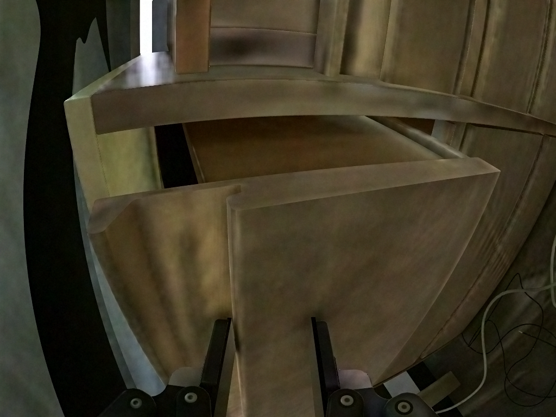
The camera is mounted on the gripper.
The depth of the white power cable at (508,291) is 54 centimeters.
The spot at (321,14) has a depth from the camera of 12 centimeters.
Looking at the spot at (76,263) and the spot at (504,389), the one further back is the spot at (504,389).
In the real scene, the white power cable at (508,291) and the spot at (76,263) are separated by 89 centimeters, point to point.
